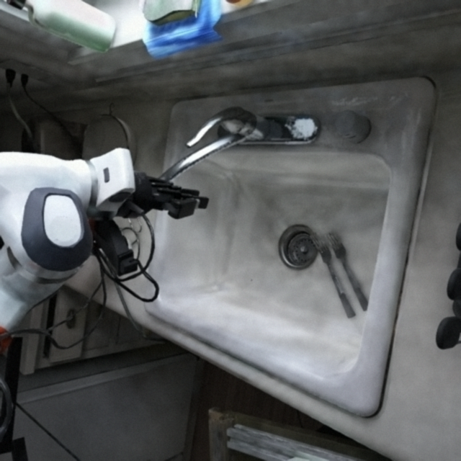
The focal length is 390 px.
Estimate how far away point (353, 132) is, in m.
0.636
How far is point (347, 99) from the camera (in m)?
0.688
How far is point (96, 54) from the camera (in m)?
0.781
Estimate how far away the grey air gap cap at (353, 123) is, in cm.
60.0
